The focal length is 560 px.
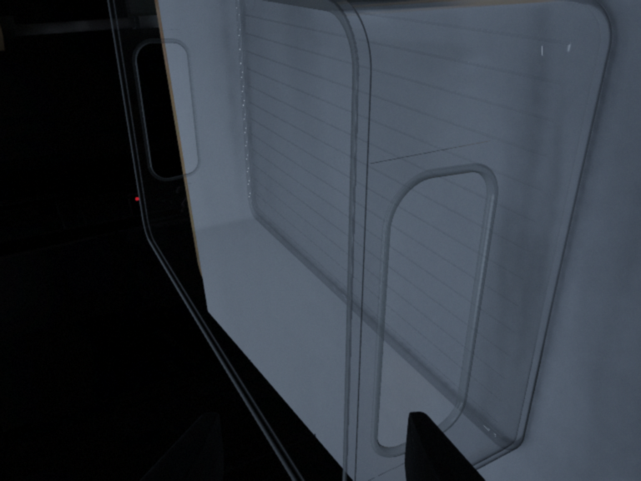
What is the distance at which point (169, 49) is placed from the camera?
49.9 centimetres

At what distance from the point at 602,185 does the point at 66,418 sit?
1.386 m

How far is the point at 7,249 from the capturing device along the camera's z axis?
1.470 metres

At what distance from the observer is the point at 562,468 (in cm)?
18.4

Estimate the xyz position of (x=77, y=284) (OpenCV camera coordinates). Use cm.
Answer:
(-68.4, 12.3, 157.2)

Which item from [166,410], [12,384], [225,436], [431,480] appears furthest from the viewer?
[225,436]

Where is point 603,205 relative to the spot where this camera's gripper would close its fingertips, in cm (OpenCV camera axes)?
(7.7, -4.8, 3.9)

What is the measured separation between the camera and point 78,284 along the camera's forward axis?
1.574m

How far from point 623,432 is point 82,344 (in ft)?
5.124

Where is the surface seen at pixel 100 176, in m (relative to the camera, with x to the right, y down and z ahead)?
(-0.743, -0.216, 1.889)

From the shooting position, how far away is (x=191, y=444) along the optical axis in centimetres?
9.3

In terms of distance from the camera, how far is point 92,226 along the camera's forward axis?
5.112 ft

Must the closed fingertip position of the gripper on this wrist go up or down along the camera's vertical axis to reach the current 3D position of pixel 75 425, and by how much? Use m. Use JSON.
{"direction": "down", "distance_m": 0.380}

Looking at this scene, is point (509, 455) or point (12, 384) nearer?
point (509, 455)

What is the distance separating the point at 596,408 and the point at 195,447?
12.8 centimetres

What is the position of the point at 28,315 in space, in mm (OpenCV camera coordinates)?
(-798, 204, 1531)

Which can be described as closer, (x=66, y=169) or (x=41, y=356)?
(x=41, y=356)

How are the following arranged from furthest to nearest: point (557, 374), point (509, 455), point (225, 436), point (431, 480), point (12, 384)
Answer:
point (225, 436) → point (12, 384) → point (509, 455) → point (557, 374) → point (431, 480)

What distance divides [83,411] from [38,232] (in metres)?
0.558

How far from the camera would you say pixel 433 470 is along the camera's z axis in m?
0.086

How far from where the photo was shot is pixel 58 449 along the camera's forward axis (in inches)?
49.23

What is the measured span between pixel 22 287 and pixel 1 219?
1.321 feet

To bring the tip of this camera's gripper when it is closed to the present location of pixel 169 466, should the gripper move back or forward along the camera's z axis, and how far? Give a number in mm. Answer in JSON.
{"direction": "back", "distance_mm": 25}

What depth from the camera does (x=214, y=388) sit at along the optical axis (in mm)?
1407

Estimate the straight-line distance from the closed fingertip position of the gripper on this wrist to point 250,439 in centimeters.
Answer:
162.7

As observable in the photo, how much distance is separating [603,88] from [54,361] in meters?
1.609

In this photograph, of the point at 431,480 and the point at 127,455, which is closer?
the point at 431,480
